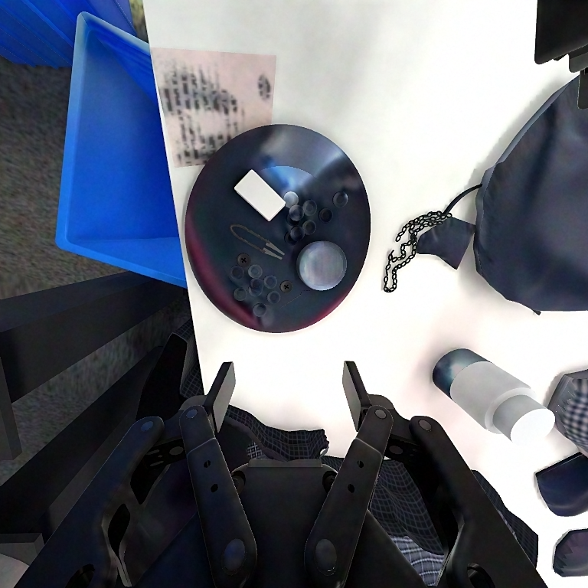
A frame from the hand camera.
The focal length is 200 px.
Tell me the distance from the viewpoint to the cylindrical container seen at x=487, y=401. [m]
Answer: Close to 0.269 m.
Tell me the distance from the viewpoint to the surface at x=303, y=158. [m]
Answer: Close to 0.245 m.
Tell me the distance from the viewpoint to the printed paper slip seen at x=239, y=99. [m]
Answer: Close to 0.226 m.
